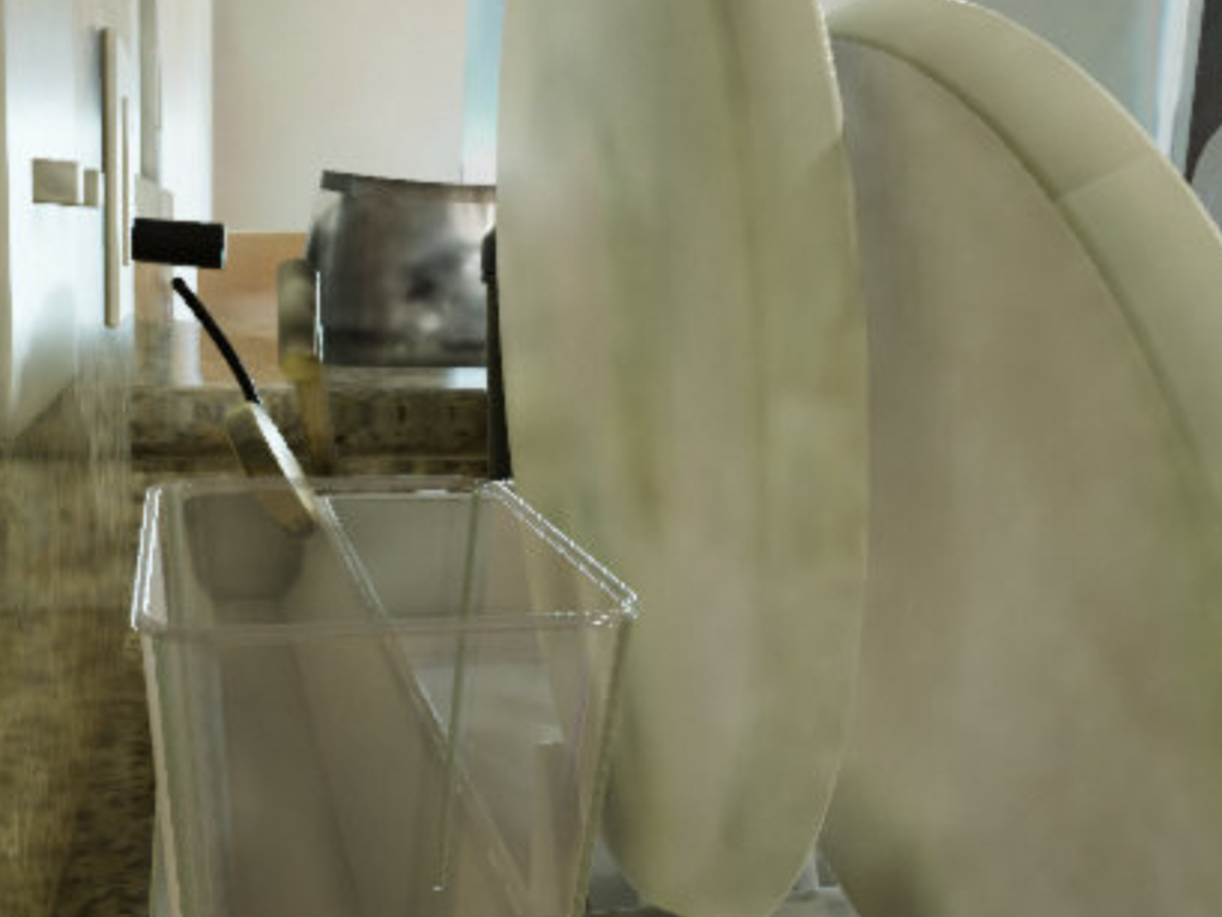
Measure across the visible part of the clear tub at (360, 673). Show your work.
Actual size ≈ 4.6 cm
Edges: (153, 730), (614, 730)
Size in pixels = 614 − 153 = 461 px
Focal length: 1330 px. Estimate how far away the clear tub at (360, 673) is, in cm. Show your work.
Distance from the camera = focal length × actual size ÷ size in pixels = 1330 × 4.6 ÷ 461 = 13.3 cm
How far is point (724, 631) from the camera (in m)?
0.222
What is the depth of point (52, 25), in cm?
32.7
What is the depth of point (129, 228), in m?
0.537
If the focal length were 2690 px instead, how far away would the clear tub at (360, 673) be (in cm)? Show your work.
Distance from the camera = focal length × actual size ÷ size in pixels = 2690 × 4.6 ÷ 461 = 26.8 cm
